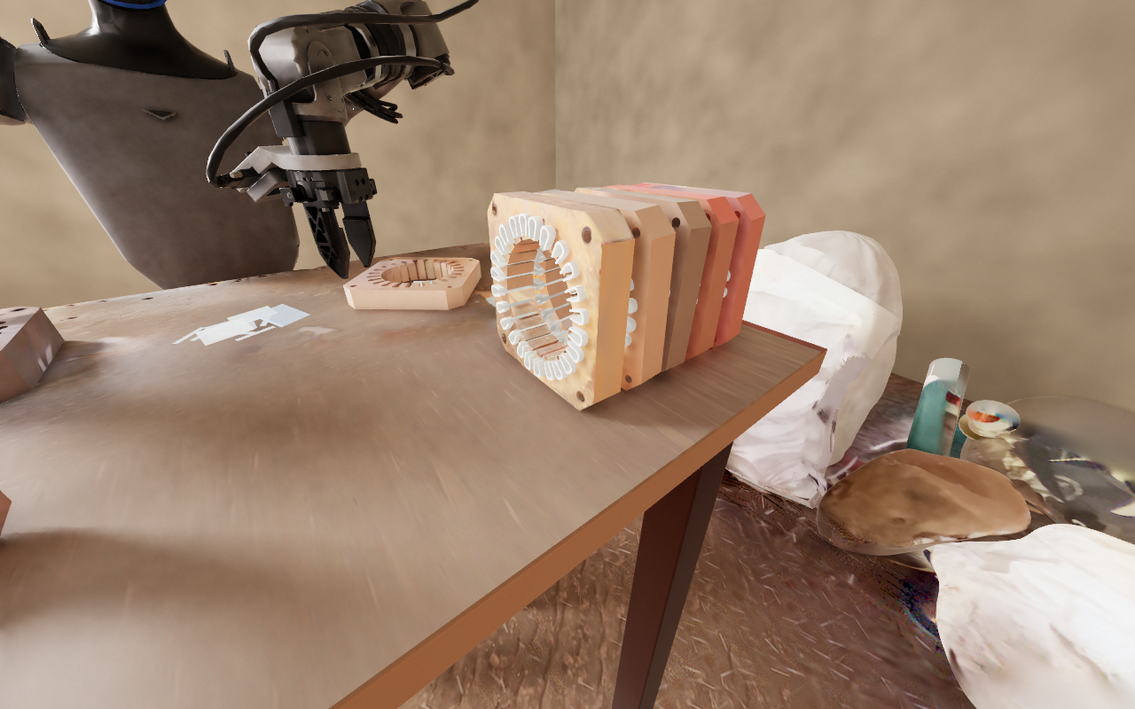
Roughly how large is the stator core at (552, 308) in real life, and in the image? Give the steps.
Real span ≈ 13.0 cm
Opposite edges: (545, 384), (563, 198)
Span in pixels = sqrt((563 - 545)^2 + (384 - 198)^2) = 187 px
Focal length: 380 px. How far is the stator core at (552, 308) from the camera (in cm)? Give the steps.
Distance = focal length * real span / span in pixels = 380 * 13.0 / 187 = 26.4 cm
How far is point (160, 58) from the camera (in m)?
0.407
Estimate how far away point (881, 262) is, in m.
1.089
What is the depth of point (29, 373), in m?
0.277
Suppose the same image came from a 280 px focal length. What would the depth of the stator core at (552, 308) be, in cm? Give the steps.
Distance = focal length * real span / span in pixels = 280 * 13.0 / 187 = 19.5 cm
